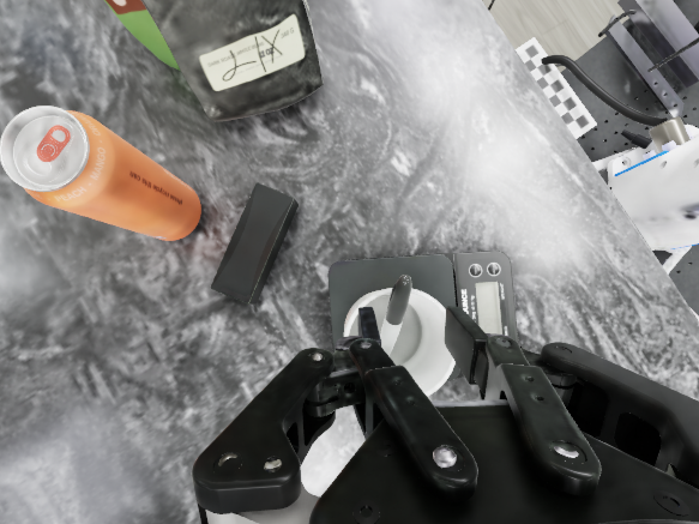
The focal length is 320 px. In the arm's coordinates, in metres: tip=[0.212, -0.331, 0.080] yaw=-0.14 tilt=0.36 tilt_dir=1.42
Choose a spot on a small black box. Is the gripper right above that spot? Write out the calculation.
Small black box: at (267, 223)
Where the gripper would land: (390, 315)
Error right in the image ≈ -0.108 m
Error up in the image ≈ 0.089 m
Image right, in the arm's axes = (cos(yaw), sin(yaw)) = (cos(-0.14), sin(-0.14)) = (0.990, -0.140)
Image up, in the arm's axes = (-sin(yaw), cos(yaw)) = (0.140, 0.990)
Move = error right × image right + error up × image up = -0.108 × (0.990, -0.140) + 0.089 × (0.140, 0.990) = (-0.094, 0.103) m
Goal = tip + move = (0.212, -0.331) + (-0.094, 0.103) = (0.118, -0.228) m
Length of the move = √((-0.094)² + 0.103²) = 0.139 m
Lined up (within 0.02 m)? 0.139 ≥ 0.02, so no
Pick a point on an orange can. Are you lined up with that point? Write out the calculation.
Orange can: at (67, 146)
Where the gripper would land: (390, 315)
Error right in the image ≈ -0.207 m
Error up in the image ≈ 0.112 m
Image right, in the arm's axes = (cos(yaw), sin(yaw)) = (cos(-0.14), sin(-0.14)) = (0.990, -0.140)
Image up, in the arm's axes = (-sin(yaw), cos(yaw)) = (0.140, 0.990)
Move = error right × image right + error up × image up = -0.207 × (0.990, -0.140) + 0.112 × (0.140, 0.990) = (-0.189, 0.140) m
Goal = tip + move = (0.212, -0.331) + (-0.189, 0.140) = (0.023, -0.191) m
Length of the move = √((-0.189)² + 0.140²) = 0.235 m
Lined up (within 0.02 m)? 0.235 ≥ 0.02, so no
